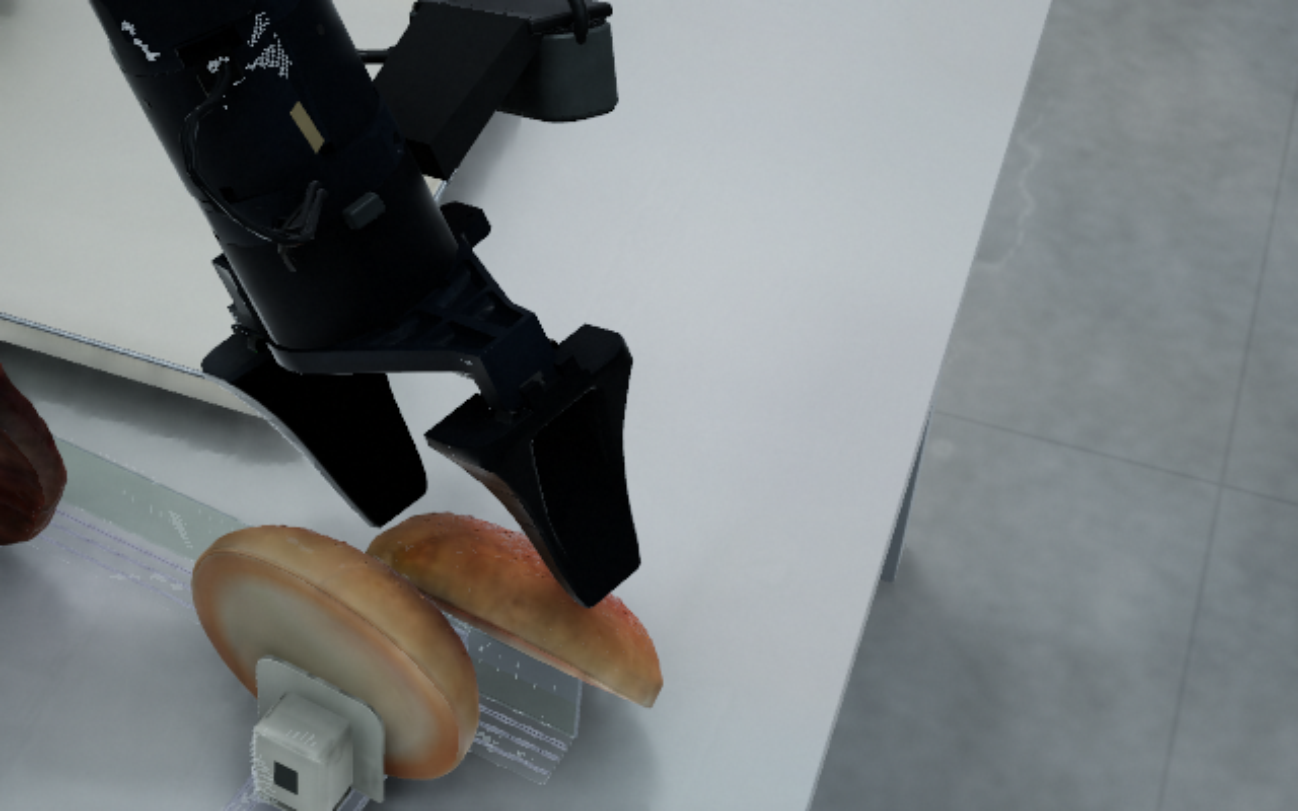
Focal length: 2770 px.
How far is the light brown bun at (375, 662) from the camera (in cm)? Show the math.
Actual size ≈ 9.2 cm
Edges: (196, 561), (478, 720)
Size in pixels = sqrt((478 - 196)^2 + (720 - 561)^2) = 324 px
Depth = focal length * actual size / size in pixels = 2770 * 9.2 / 324 = 78.7 cm
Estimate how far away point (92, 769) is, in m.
0.818
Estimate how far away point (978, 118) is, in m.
1.048
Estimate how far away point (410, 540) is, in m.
0.788
